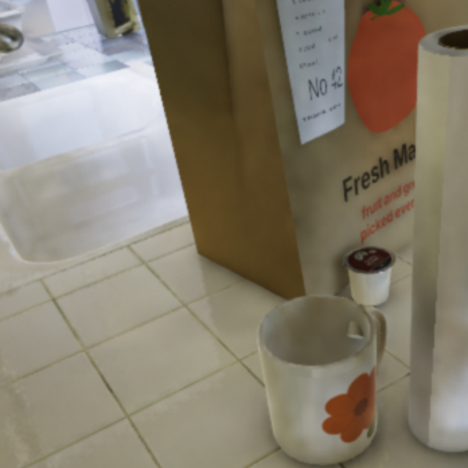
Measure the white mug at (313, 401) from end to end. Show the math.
Actual span: about 12.5 cm
Edges: (307, 462), (326, 294)
Apparent span = sqrt((326 - 307)^2 + (462 - 294)^2) = 169 px
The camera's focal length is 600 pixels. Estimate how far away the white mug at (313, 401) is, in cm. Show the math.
Distance from the camera = focal length * actual span / apparent span = 600 * 12.5 / 169 = 44.4 cm
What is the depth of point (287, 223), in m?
0.559
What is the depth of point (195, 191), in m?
0.656
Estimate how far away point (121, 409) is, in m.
0.524
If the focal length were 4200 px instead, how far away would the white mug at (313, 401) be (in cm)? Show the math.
Distance from the camera = focal length * actual span / apparent span = 4200 * 12.5 / 169 = 310.7 cm
